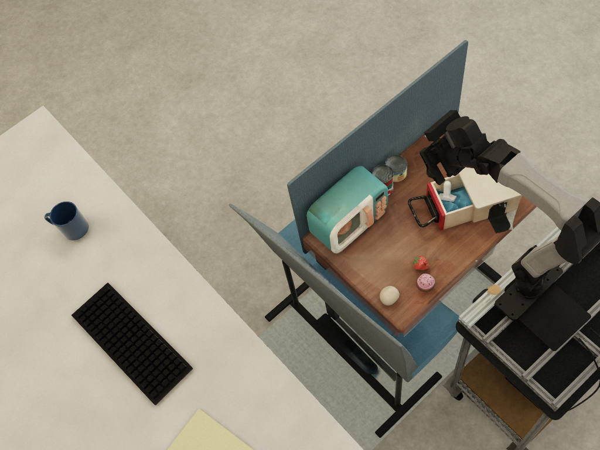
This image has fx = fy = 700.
[request] Measure longest side of the mug near [72, 218]. Measure in meters.
[reply] 0.12 m
[request] Edge to edge, how wide is the computer keyboard near [124, 331] (meters)?
[reply] 0.13 m
[request] Tell me how far into the scene the wooden drawer near [432, 187] sits, measured from the camera. Measure in meters.
[reply] 1.95 m
